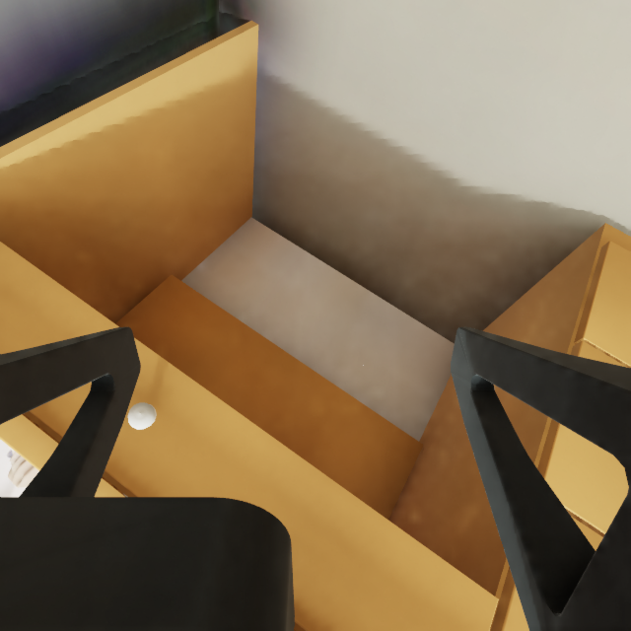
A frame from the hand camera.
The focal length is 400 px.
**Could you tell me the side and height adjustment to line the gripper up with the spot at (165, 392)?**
Before approaching the spot at (165, 392), the arm must first move 15.1cm to the left and 20.8cm down.

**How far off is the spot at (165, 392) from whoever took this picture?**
The distance between the lens and the spot at (165, 392) is 41.8cm.

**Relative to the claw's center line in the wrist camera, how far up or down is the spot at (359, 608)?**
In the wrist view, the vertical jog that puts the tool tip in line with the spot at (359, 608) is 33.4cm down.

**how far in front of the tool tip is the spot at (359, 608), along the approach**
The approach-axis offset between the TCP and the spot at (359, 608) is 9.3cm.

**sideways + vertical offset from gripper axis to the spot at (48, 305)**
In the gripper's own frame, pointing the fingers straight at the spot at (48, 305) calls for a shift of 29.0cm to the left and 13.9cm down.

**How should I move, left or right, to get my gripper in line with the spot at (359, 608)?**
Compared with the jaws, the spot at (359, 608) is off to the right.

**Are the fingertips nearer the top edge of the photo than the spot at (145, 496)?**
Yes.

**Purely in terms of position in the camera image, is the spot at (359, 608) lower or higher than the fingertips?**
In the camera image, the spot at (359, 608) appears lower than the fingertips.

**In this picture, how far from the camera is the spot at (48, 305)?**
The distance between the lens and the spot at (48, 305) is 44.4cm.

